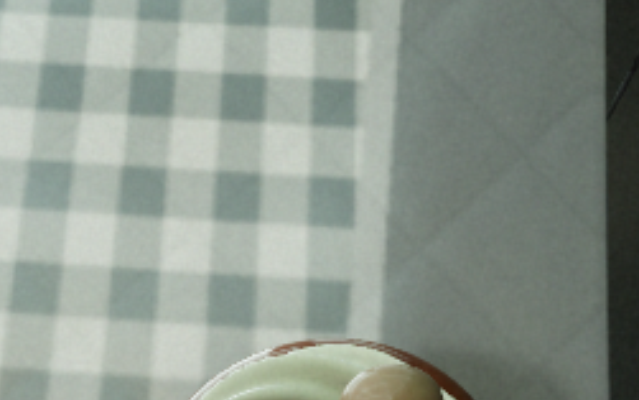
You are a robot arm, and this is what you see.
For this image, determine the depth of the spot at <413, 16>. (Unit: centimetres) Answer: Roughly 21.7 cm.
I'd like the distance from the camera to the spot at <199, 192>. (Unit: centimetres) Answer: About 20.5 cm.
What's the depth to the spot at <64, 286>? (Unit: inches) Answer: Roughly 7.9 in from the viewpoint.
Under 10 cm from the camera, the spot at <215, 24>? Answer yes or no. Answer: no
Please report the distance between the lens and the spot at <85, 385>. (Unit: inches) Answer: Approximately 7.6 in.
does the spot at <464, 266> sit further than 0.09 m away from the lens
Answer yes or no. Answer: yes
